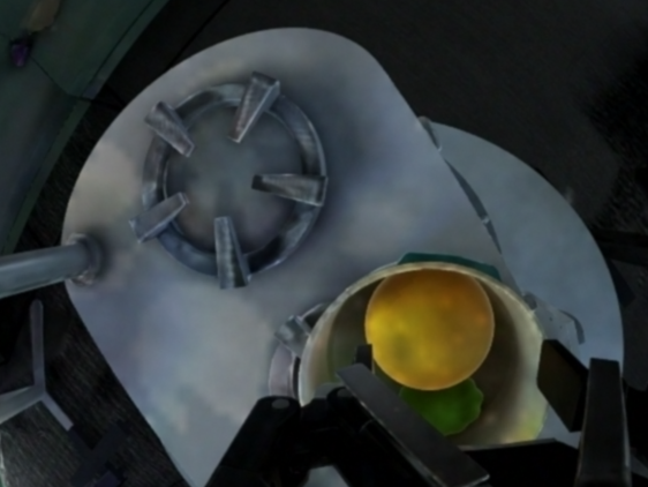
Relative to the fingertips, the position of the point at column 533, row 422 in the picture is lower.
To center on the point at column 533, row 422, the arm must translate right.
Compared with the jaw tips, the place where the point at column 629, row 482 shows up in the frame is lower.
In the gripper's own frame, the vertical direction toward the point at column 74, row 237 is up.
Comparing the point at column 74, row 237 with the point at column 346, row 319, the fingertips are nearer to the point at column 346, row 319.
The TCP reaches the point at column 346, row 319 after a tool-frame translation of 51 mm to the left, 10 mm down and 74 mm forward.
